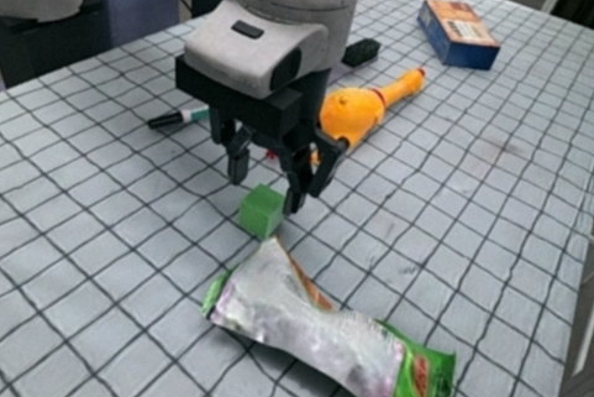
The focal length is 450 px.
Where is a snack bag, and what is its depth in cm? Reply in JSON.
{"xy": [425, 375], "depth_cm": 35.5}
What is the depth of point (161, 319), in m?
0.394
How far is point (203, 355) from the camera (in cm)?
37.6
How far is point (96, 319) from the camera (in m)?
0.386
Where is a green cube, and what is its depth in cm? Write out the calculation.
Position in the image: (256, 210)
Edge pixels: (249, 231), (273, 190)
Apparent size = √((273 - 249)² + (231 - 190)²) = 48 px
Physical size ≈ 5.0 cm
Distance from the camera = focal length · physical size / apparent size = 450 · 5.0 / 48 = 46.9 cm
